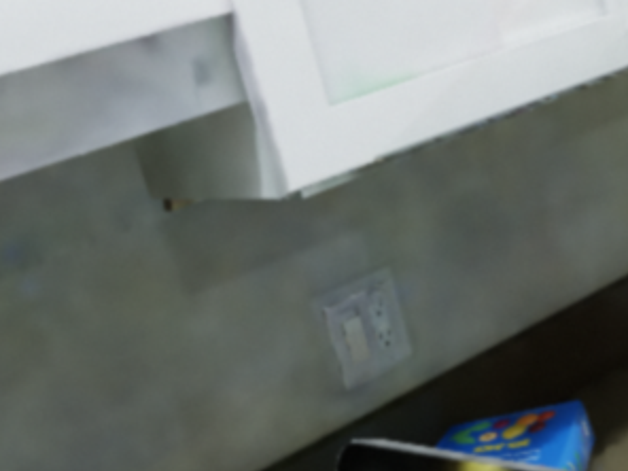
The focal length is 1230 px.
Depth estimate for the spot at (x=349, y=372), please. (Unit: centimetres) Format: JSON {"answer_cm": 143}
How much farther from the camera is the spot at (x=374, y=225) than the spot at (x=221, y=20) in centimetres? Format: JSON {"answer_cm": 42}
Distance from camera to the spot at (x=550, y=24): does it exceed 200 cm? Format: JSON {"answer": false}
